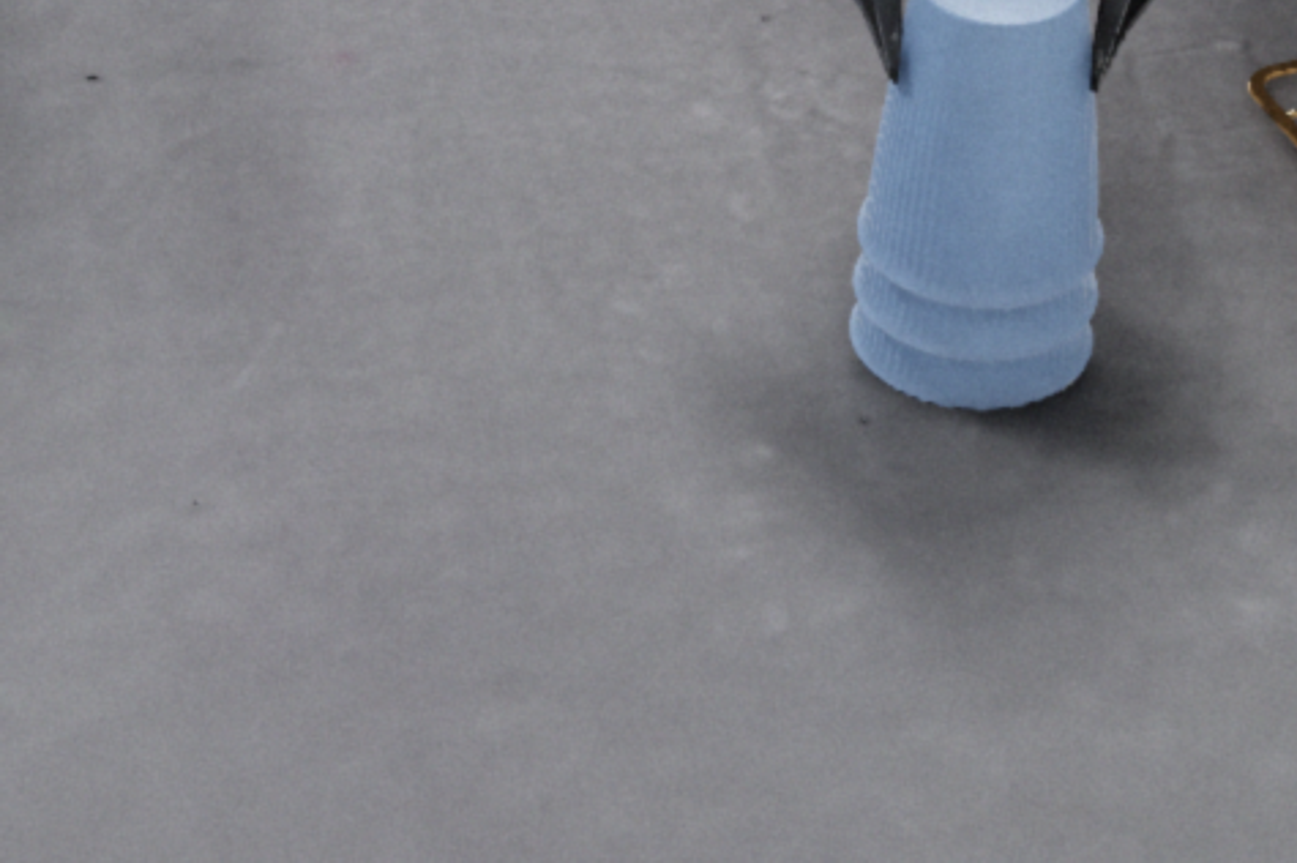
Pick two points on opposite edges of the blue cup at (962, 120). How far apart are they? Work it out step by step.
True size ≈ 7.3 cm
Edges: (879, 120), (1096, 120)
Size in the image = 1096 - 879 = 217 px
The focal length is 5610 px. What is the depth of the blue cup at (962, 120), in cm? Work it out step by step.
Depth = focal length * true size / size in the image = 5610 * 7.3 / 217 = 188.7 cm
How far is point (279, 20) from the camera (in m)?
2.061
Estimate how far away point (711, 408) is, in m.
1.898
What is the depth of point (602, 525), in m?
1.843
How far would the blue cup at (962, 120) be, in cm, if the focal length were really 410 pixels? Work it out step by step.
Depth = focal length * true size / size in the image = 410 * 7.3 / 217 = 13.8 cm
